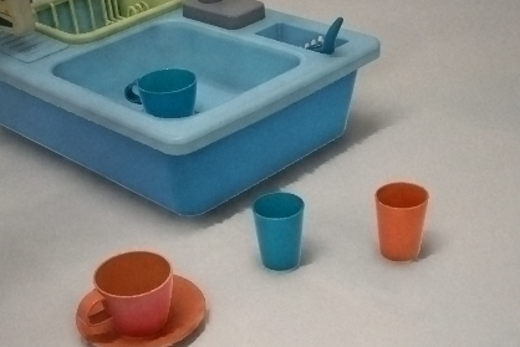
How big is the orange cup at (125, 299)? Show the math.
Real size ≈ 6.3 cm
Endpoints: (118, 331), (137, 250)
Size in pixels = √((137 − 118)² + (331 − 250)²) = 83 px
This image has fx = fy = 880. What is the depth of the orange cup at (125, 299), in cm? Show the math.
Depth = focal length × real size / size in pixels = 880 × 6.3 / 83 = 66.8 cm
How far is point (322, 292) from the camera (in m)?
0.672
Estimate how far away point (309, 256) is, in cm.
71.3
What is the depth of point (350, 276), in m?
0.685
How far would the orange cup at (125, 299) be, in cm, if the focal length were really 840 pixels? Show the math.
Depth = focal length × real size / size in pixels = 840 × 6.3 / 83 = 63.8 cm
